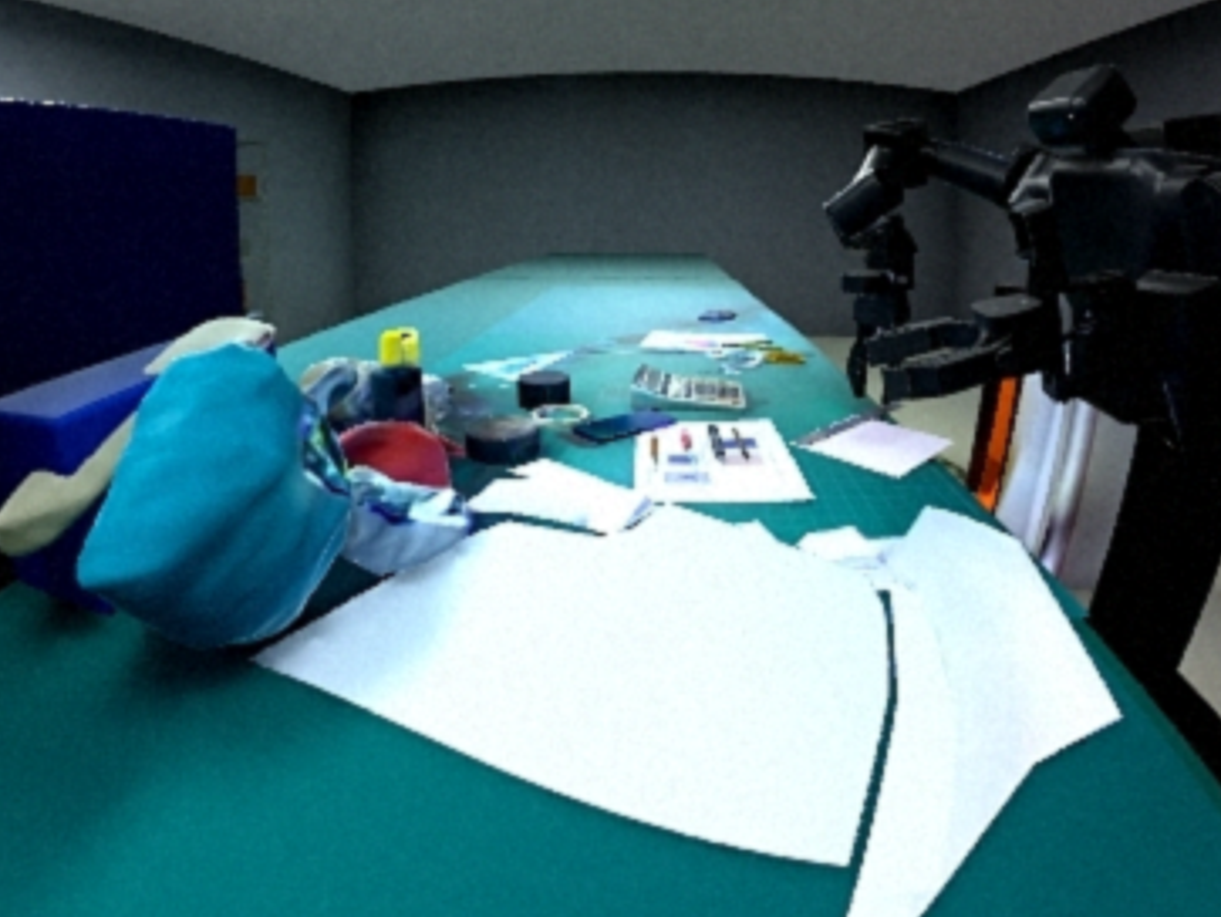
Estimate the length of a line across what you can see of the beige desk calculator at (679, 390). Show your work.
Physical size ~ 19.5 cm
Edges: (631, 385), (745, 399)
Apparent size = sqrt((745 - 631)**2 + (399 - 385)**2) = 115 px
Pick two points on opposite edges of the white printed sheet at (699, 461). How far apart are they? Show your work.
Physical size ~ 21.4 cm
Edges: (634, 461), (796, 461)
Apparent size = 796 - 634 = 162 px
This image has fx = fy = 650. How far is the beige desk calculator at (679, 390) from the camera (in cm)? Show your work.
Depth = focal length * physical size / apparent size = 650 * 19.5 / 115 = 110.2 cm
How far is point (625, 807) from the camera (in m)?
0.31
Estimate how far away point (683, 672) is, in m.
0.43
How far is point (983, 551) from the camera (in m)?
0.57
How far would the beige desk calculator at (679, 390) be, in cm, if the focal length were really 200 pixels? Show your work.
Depth = focal length * physical size / apparent size = 200 * 19.5 / 115 = 33.9 cm
